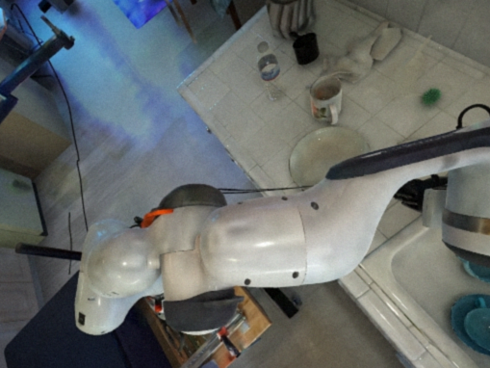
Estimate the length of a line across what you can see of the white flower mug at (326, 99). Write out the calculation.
Real span ≈ 8.4 cm
Opposite edges: (310, 99), (341, 99)
Span in the image = 341 - 310 = 31 px
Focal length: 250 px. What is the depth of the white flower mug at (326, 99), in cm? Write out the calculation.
Distance = focal length * real span / span in the image = 250 * 8.4 / 31 = 67.7 cm
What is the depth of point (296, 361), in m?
1.409
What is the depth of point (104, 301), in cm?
52.2
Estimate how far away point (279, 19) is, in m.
0.853
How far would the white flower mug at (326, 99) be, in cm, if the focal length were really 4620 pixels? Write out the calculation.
Distance = focal length * real span / span in the image = 4620 * 8.4 / 31 = 1251.9 cm
